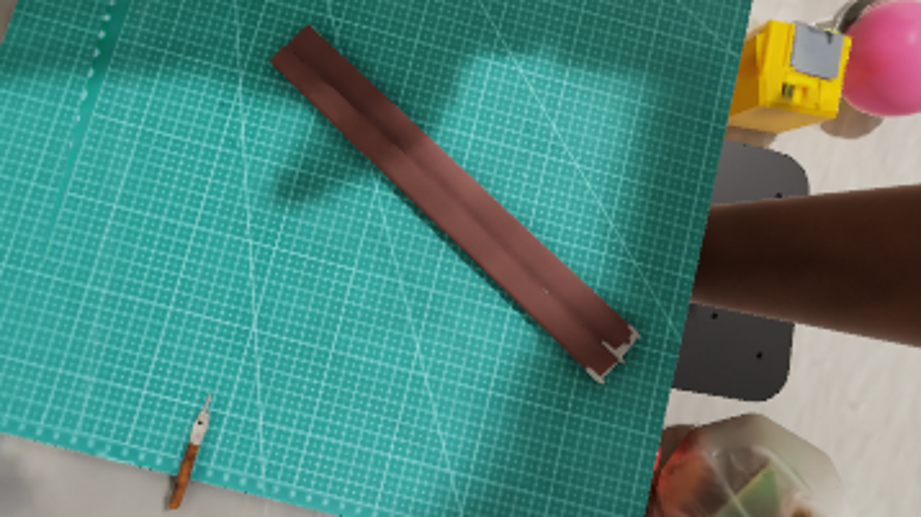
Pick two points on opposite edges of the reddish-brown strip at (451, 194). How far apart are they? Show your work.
Physical size ≈ 28.1 cm
Edges: (291, 38), (623, 362)
Apparent size = √((623 − 291)² + (362 − 38)²) = 464 px
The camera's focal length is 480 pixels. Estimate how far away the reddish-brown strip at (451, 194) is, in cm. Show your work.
Distance = focal length × physical size ÷ apparent size = 480 × 28.1 ÷ 464 = 29.1 cm
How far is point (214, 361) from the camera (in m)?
0.283
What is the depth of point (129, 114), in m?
0.294
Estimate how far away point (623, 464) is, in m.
0.291
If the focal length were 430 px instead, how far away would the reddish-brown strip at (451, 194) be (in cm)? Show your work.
Distance = focal length × physical size ÷ apparent size = 430 × 28.1 ÷ 464 = 26.0 cm
